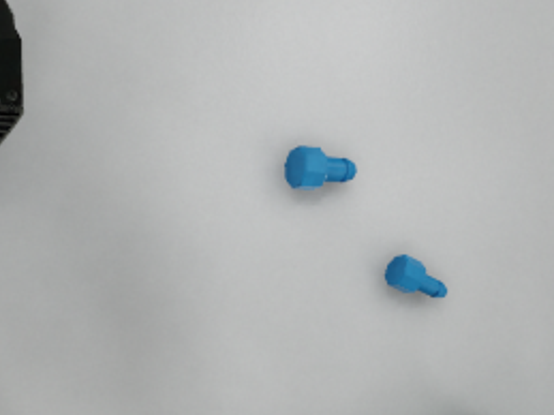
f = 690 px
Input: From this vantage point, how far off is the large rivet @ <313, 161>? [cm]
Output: The camera is 36.5 cm from the large rivet @ <313, 161>.
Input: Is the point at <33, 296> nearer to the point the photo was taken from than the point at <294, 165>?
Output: yes
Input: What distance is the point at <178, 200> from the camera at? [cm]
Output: Looks like 34.7 cm.
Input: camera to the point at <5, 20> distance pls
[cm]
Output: Maybe 21.7 cm.
